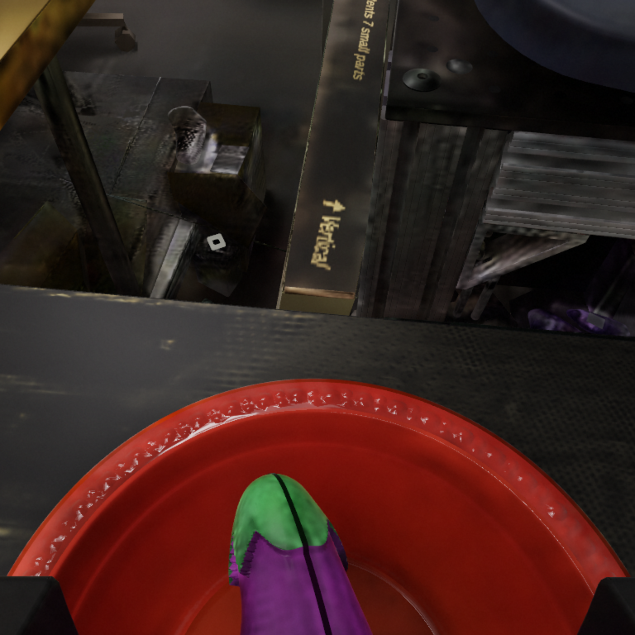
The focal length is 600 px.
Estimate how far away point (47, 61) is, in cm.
40.1
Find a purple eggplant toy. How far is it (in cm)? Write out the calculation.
Location: (273, 518)
Opposite edges: (229, 553), (345, 553)
Apparent size = 345 - 229 = 116 px
Real size: about 2.9 cm
Depth = focal length * real size / apparent size = 600 * 2.9 / 116 = 15.0 cm
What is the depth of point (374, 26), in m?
0.55
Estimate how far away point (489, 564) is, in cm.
17.9
